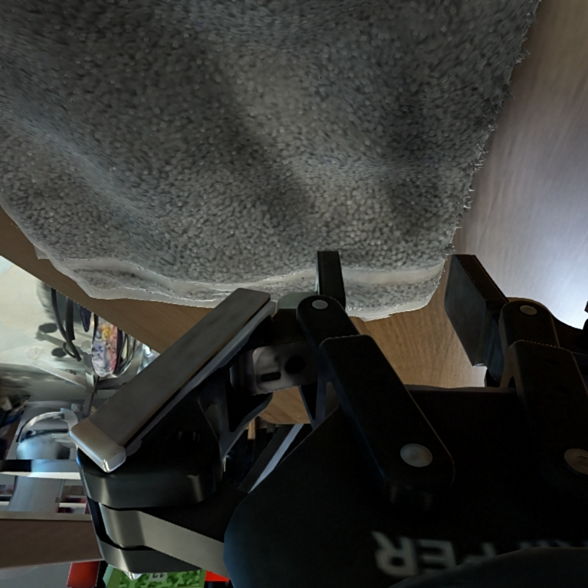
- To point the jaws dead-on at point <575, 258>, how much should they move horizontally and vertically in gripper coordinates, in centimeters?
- Right by 9.3 cm and down by 1.5 cm
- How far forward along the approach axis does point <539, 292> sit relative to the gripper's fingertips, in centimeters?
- About 7.3 cm
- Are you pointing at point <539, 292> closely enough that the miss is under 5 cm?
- No
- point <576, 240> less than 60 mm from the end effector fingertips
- No
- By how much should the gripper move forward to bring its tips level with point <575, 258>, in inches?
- About 2.0 in
